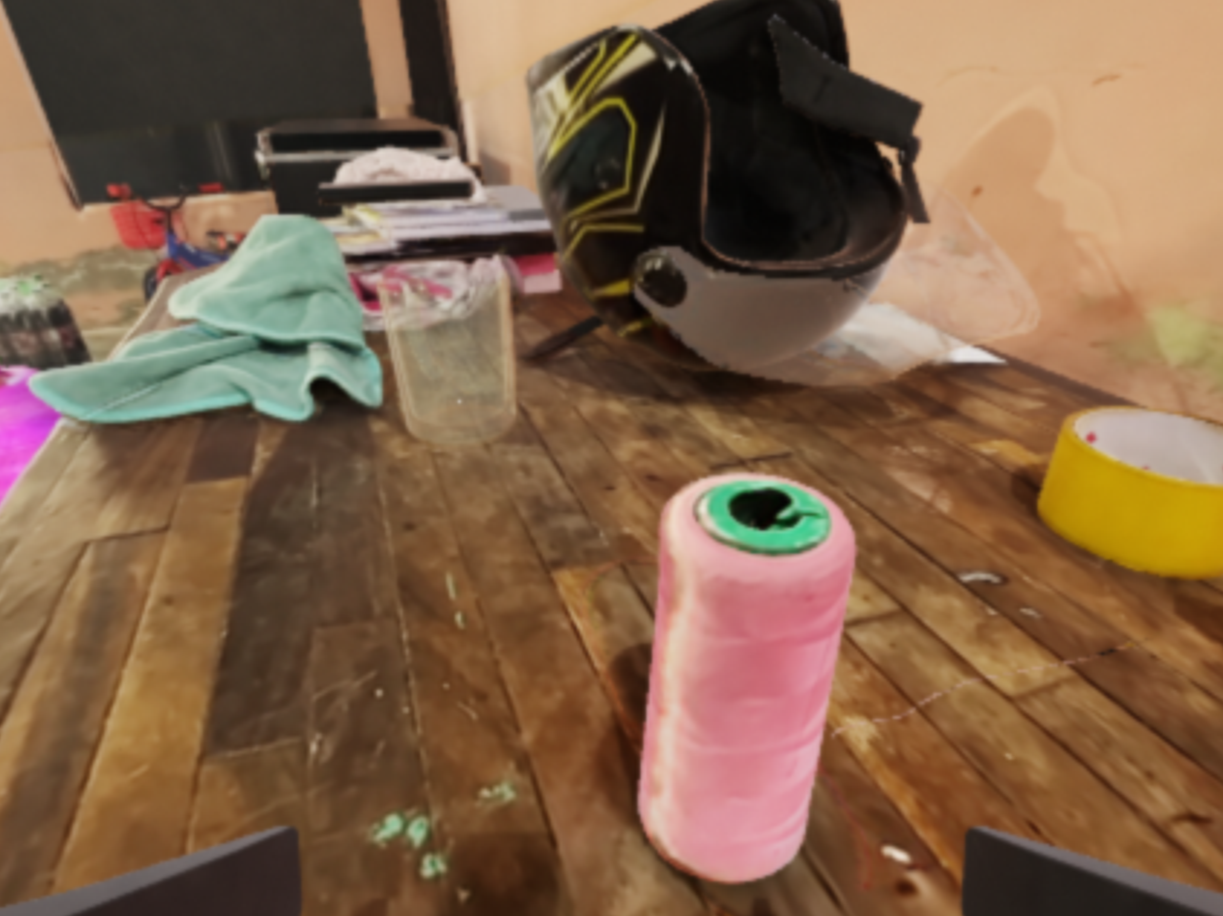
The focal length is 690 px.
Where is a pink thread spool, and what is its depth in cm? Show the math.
Pixel: (740, 810)
Edges: (652, 670), (831, 685)
Size in the image = √((831 − 652)² + (685 − 670)²) = 180 px
Actual size ≈ 4.4 cm
Distance = focal length × actual size ÷ size in the image = 690 × 4.4 ÷ 180 = 16.9 cm
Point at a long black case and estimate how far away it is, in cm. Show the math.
Pixel: (378, 192)
Edges: (319, 194), (474, 188)
Size in the image = √((474 − 319)² + (194 − 188)²) = 155 px
Actual size ≈ 15.5 cm
Distance = focal length × actual size ÷ size in the image = 690 × 15.5 ÷ 155 = 69.0 cm
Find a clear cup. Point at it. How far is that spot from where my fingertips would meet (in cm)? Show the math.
Where the fingertips would meet: pixel (631, 867), depth ≈ 10.4 cm
Clear cup: pixel (447, 340), depth ≈ 40.7 cm
Forward = object depth − fingertip depth = 40.7 − 10.4 = 30.3 cm
Right of the fingertips ≈ -10.1 cm
Down from the fingertips ≈ -15.5 cm
Distance = √(forward² + right² + down²) = √(30.3² + (-10.1)² + (-15.5)²) = 35.5 cm
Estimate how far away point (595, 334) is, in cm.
64.5
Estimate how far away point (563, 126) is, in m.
0.40
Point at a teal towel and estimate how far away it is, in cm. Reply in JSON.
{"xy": [227, 357], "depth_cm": 51.6}
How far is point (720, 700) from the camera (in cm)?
16.3
